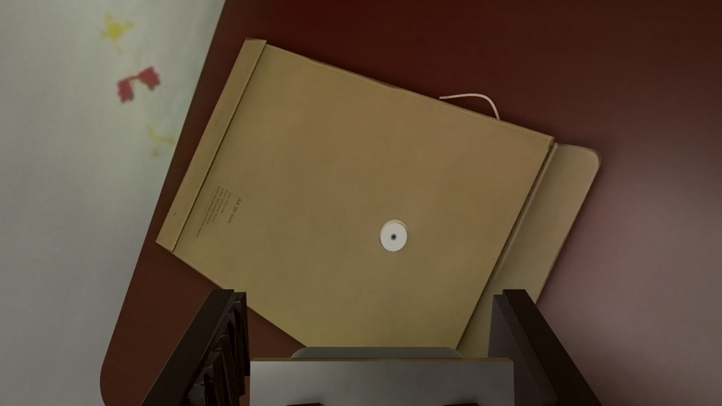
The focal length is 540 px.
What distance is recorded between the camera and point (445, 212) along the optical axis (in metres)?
0.43

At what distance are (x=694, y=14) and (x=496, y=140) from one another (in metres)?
0.16

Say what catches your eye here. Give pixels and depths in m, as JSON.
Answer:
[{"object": "brown paper file folder", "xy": [258, 206], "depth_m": 0.515}]

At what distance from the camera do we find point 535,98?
423 millimetres

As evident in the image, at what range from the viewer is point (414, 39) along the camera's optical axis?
483 mm

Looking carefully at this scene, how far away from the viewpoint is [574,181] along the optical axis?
14.96 inches

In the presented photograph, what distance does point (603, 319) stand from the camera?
0.37 m

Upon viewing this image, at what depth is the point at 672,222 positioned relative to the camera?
364 millimetres

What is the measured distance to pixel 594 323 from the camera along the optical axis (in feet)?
1.23

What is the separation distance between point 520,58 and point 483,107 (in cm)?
4.8

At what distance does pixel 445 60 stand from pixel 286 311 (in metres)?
0.26

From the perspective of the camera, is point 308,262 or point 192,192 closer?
point 308,262

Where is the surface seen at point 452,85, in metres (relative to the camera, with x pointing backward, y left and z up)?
(-0.458, -0.077, 0.100)

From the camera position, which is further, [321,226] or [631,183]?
[321,226]

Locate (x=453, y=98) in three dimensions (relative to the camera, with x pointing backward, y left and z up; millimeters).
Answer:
(-455, -78, 88)

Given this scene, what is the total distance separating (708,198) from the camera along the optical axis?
357mm

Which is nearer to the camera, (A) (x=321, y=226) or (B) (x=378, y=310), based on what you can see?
(B) (x=378, y=310)

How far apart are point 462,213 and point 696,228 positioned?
157 mm
